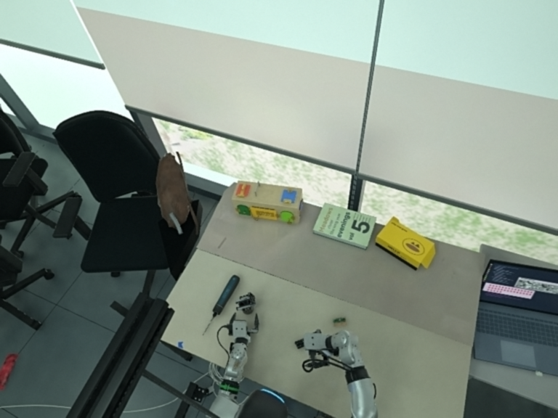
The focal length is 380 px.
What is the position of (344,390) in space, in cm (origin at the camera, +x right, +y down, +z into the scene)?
(23.1, 64.4, 133.3)

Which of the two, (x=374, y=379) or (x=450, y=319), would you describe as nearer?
(x=374, y=379)

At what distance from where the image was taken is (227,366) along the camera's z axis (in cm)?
129.8

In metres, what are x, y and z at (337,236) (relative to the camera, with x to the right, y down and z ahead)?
(0.258, 0.123, 1.655)

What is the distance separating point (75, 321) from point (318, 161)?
184.4 centimetres

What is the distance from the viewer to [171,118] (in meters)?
2.221

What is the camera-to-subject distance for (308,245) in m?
1.680

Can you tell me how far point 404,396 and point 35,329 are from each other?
220.9 centimetres

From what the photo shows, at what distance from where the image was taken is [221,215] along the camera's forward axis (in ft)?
5.944

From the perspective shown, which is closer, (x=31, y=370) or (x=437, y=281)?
(x=437, y=281)

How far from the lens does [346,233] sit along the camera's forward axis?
1.662 metres

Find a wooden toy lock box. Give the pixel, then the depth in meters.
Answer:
(288,208), 1.659 meters

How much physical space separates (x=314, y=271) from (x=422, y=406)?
62.4 cm

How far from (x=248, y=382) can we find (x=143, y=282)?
0.972 m

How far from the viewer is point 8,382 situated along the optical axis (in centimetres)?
221.0

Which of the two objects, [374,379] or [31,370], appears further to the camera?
[31,370]

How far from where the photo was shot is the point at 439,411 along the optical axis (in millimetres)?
1274

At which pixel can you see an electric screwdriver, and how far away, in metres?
(222, 303), 1.516 metres

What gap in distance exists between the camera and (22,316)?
7.641ft
